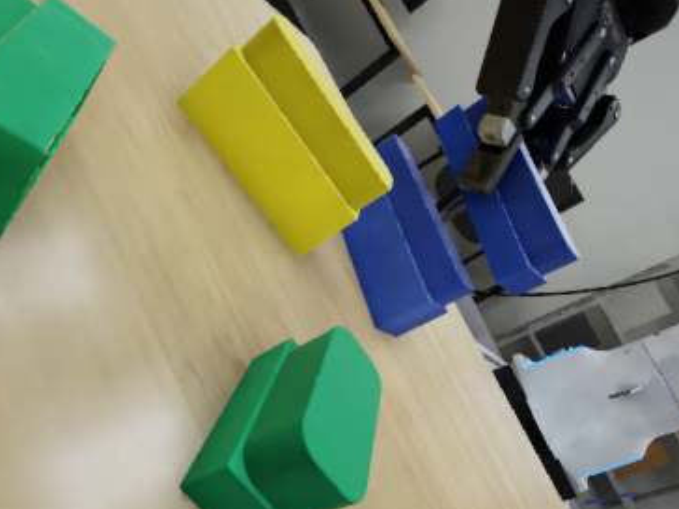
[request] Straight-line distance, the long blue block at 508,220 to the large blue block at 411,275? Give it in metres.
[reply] 0.061 meters.
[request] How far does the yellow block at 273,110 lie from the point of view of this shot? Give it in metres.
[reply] 0.227 meters.
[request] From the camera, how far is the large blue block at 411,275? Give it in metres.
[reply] 0.293 meters.
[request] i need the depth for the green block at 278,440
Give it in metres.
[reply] 0.113 meters.
